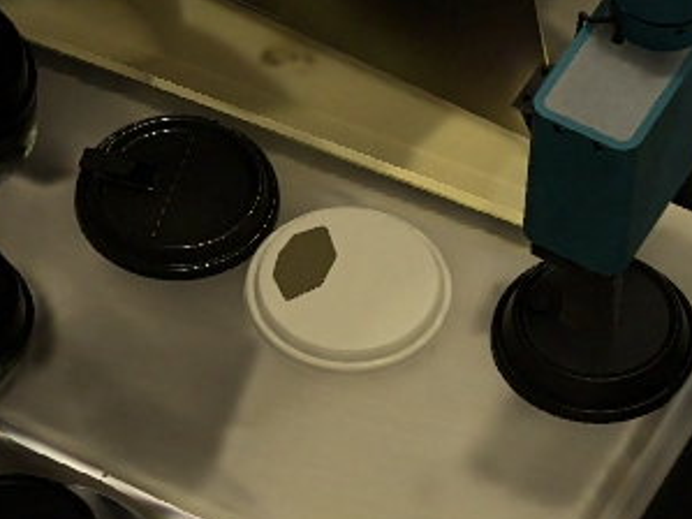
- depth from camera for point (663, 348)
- 7.7 feet
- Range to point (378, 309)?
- 7.8 feet
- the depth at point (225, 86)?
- 8.0 feet
